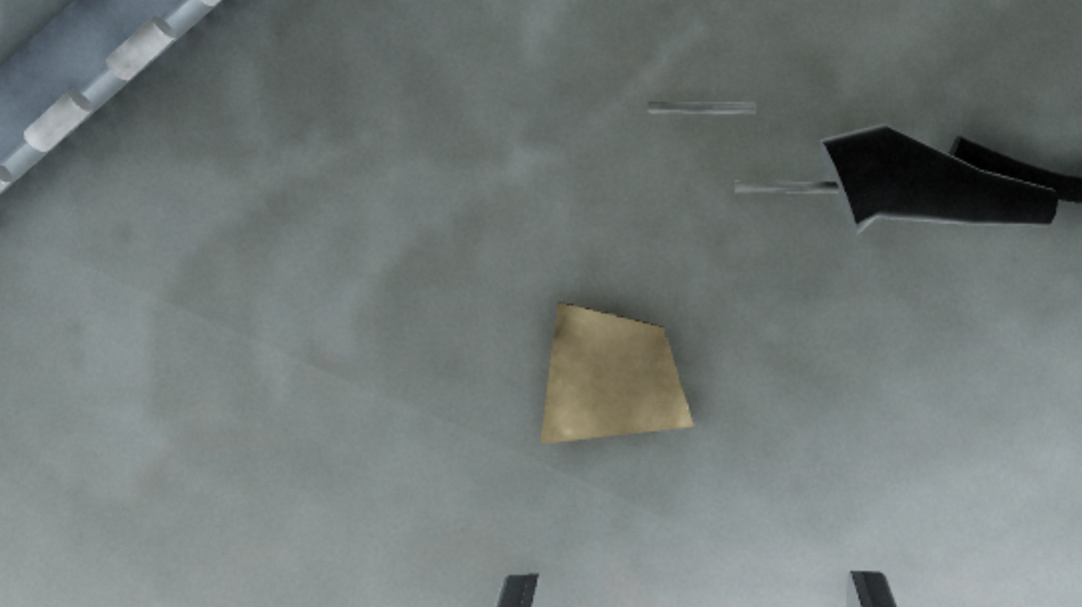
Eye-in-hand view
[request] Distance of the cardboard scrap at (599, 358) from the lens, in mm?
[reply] 264
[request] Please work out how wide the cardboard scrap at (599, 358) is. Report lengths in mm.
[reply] 29
